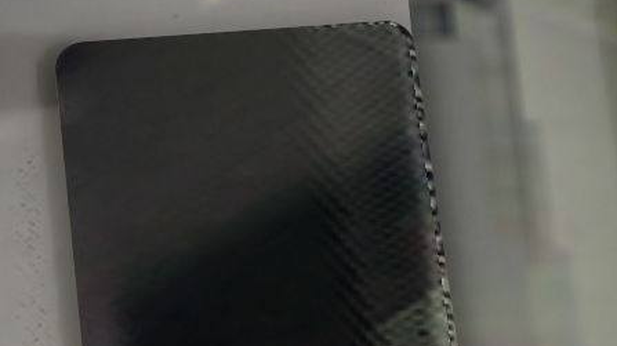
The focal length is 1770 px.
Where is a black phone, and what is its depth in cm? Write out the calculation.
Position in the image: (185, 228)
Endpoints: (77, 303), (445, 267)
Size in pixels = √((445 - 77)² + (303 - 267)²) = 370 px
Actual size ≈ 9.5 cm
Distance = focal length × actual size / size in pixels = 1770 × 9.5 / 370 = 45.4 cm
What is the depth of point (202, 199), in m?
0.464
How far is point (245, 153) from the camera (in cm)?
47.0
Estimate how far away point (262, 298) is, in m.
0.454
